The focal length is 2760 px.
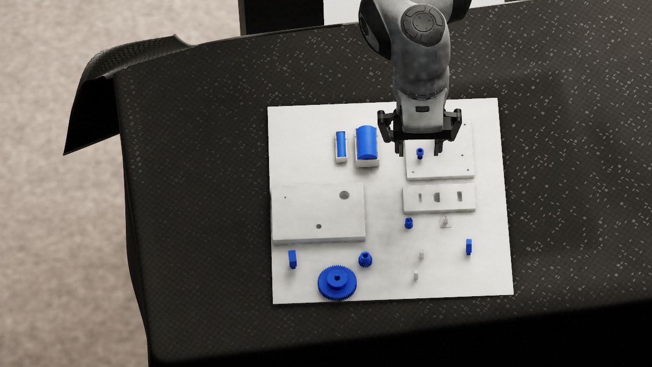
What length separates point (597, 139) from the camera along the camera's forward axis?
456.5 cm

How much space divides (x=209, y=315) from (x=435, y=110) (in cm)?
49.0

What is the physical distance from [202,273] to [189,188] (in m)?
0.17

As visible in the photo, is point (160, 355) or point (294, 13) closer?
point (160, 355)

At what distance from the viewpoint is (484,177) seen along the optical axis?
452.0 cm

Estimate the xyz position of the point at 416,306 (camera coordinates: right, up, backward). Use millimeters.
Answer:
(143, -195, -4391)

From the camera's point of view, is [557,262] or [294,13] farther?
[294,13]

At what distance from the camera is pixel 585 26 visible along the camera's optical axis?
4.69 meters

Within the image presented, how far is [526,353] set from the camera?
176.08 inches

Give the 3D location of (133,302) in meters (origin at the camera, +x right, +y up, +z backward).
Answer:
(-0.371, -0.229, -5.331)

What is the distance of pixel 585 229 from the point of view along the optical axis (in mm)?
4468

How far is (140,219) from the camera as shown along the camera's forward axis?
14.737 ft

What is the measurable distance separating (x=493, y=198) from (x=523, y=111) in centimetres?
18.6

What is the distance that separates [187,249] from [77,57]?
128.1 cm

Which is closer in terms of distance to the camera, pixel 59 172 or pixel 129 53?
pixel 129 53

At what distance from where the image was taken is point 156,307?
173.26 inches

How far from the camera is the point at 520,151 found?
4.55 meters
